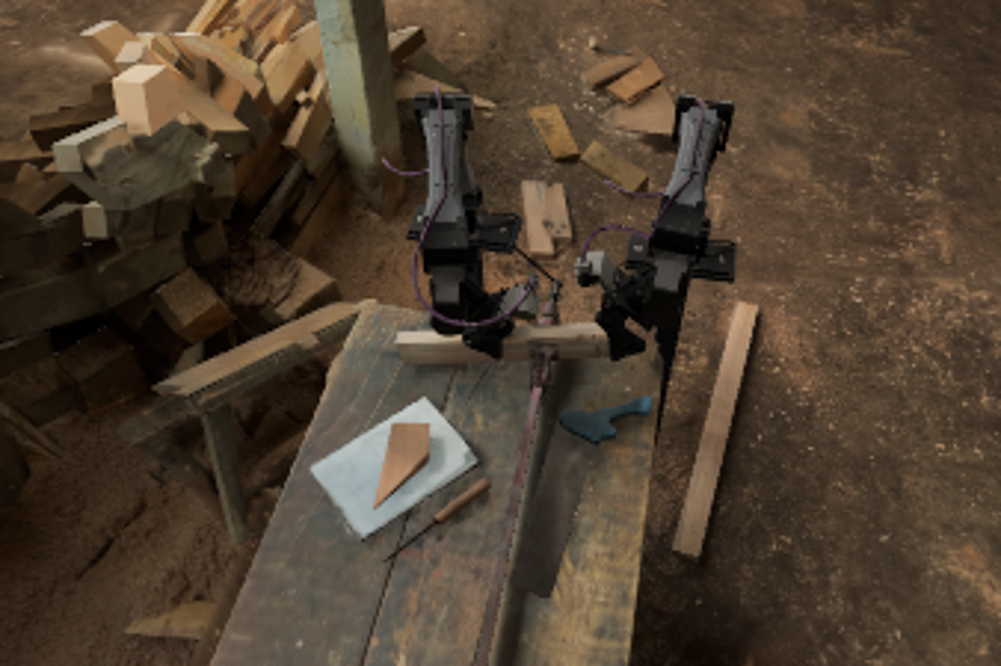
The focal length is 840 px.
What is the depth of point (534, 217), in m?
2.824
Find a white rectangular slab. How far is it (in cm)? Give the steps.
Location: (353, 472)
Opposite edges: (334, 505), (452, 428)
Size in the image = √((452 - 334)² + (505 - 428)²) = 141 px
Physical size ≈ 23.4 cm
Distance from the camera = focal length · physical size / size in the image = 840 · 23.4 / 141 = 139.4 cm
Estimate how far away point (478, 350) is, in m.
1.472
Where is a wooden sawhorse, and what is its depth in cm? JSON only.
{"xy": [226, 469], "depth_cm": 176.2}
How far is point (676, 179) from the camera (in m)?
1.256
